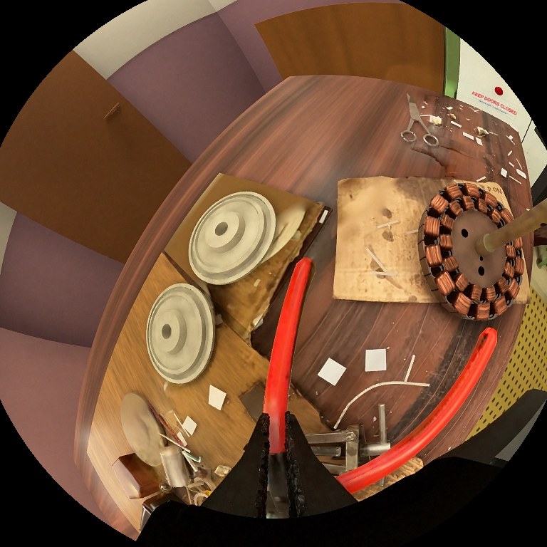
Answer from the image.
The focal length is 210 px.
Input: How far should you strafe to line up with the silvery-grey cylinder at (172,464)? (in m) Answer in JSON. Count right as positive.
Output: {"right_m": -0.131}
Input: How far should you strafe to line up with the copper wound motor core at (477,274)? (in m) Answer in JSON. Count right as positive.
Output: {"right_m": 0.180}
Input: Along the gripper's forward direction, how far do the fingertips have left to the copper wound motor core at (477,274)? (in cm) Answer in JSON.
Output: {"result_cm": 5.1}
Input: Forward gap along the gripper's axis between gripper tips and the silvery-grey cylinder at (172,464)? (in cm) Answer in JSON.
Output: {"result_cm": 1.3}
